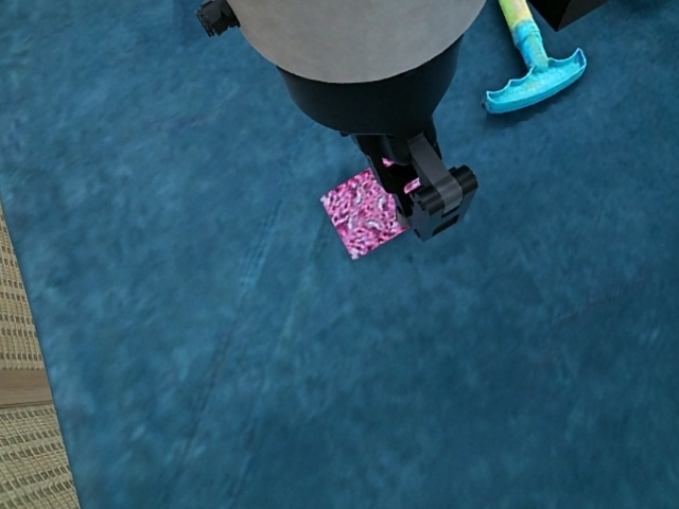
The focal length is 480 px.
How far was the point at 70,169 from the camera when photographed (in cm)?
40.4

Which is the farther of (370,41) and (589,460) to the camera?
(589,460)

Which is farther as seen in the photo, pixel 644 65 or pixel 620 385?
pixel 644 65

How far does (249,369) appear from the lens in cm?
34.5

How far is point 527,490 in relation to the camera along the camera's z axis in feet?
1.000

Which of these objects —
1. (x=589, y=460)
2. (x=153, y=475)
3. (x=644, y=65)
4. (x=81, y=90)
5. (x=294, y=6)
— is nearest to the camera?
(x=294, y=6)

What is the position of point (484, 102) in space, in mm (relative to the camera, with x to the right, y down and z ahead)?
(106, -111, 348)

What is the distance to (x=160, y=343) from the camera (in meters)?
0.358

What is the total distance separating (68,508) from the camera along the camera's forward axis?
59.7cm

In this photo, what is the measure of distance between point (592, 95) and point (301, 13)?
32.1cm

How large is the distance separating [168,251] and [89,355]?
0.098 m

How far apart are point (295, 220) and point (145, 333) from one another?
0.143 meters

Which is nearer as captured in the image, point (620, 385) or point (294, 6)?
point (294, 6)

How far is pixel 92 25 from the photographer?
437 millimetres

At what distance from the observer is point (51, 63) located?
43.3 centimetres

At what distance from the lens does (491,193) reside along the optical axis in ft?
1.159

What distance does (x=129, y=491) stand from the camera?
336mm

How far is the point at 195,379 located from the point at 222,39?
0.943 ft

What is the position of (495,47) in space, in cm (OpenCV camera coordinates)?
(12.5, -16.6, 38.1)

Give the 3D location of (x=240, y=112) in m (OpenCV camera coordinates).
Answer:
(-0.083, -0.118, 0.396)

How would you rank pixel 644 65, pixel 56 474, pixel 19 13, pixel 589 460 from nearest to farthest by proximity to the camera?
pixel 589 460, pixel 644 65, pixel 19 13, pixel 56 474

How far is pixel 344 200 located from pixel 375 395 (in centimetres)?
14.5

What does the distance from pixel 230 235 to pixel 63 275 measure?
0.464 feet
